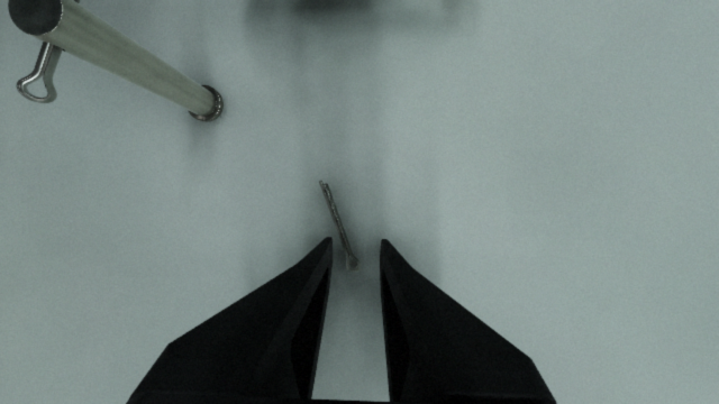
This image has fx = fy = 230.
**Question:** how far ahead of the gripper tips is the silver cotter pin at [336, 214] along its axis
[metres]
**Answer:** 0.009 metres

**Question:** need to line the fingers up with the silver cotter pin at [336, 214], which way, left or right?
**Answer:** Left

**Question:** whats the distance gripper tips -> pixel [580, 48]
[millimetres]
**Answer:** 156 millimetres

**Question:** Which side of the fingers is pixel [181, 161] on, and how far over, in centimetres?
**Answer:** 9.4 centimetres to the left

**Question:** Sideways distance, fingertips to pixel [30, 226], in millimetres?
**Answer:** 176 millimetres to the left

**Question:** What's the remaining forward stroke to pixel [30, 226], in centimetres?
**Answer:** 0.6 centimetres

